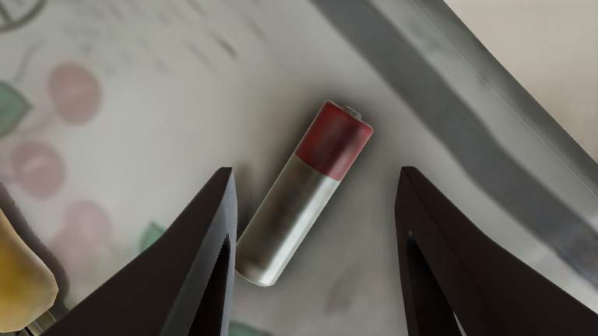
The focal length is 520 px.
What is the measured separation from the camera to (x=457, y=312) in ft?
0.265

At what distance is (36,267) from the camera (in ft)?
0.466

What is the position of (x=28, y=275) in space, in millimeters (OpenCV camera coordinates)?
(-72, 29, 139)

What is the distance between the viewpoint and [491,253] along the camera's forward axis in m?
0.081

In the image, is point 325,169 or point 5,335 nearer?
point 325,169

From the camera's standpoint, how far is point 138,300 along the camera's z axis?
0.070m

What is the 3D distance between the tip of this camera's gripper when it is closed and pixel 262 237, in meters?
0.021

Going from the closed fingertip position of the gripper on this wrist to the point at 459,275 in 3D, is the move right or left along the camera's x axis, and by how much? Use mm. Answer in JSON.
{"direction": "right", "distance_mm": 20}

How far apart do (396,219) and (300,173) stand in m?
0.025

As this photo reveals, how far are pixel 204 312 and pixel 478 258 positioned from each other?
5.5 cm

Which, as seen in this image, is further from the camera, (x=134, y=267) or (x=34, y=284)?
(x=34, y=284)

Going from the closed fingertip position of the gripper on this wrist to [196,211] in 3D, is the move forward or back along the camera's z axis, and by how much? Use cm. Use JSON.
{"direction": "back", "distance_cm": 2.7}

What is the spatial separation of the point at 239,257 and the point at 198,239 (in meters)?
0.049

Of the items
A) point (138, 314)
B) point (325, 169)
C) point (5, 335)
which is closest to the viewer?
point (138, 314)

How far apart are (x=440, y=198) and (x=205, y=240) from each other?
44 mm

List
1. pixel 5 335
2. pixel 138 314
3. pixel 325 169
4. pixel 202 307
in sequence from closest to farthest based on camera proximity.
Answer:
1. pixel 138 314
2. pixel 202 307
3. pixel 325 169
4. pixel 5 335

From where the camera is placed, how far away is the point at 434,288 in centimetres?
10.8

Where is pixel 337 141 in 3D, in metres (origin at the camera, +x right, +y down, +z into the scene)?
(0.009, -0.006, 0.125)

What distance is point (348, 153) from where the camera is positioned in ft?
0.414

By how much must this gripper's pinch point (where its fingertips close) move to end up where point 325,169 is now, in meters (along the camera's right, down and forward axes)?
(0.002, -0.004, 0.005)

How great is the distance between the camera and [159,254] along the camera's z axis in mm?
80

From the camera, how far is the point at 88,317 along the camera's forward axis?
66 millimetres

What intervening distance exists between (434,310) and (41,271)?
0.342 feet

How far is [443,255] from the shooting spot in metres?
0.086

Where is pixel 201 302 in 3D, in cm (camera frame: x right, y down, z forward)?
(-2.0, 2.7, 10.6)

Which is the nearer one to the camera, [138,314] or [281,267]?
[138,314]

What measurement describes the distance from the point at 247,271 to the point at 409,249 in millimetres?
42
